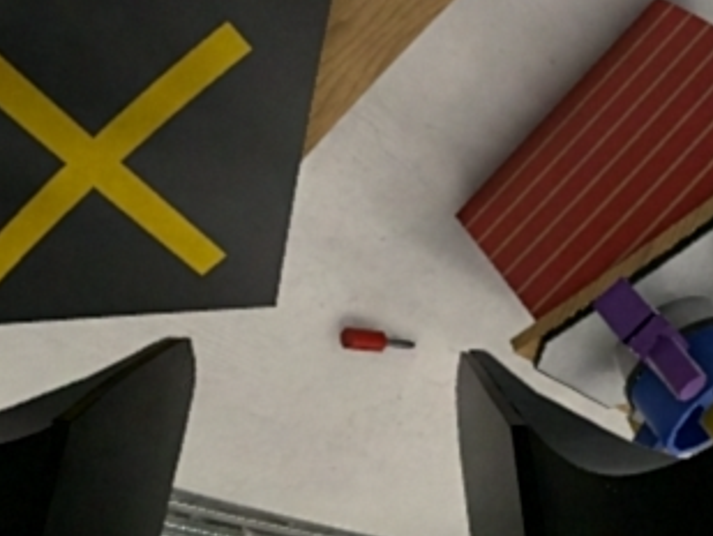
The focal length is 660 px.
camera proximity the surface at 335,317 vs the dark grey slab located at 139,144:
dark grey slab located at 139,144
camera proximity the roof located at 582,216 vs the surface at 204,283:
surface at 204,283
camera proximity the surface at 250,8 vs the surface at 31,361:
surface at 250,8
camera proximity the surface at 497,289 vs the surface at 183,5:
surface at 183,5
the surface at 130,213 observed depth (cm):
19.7
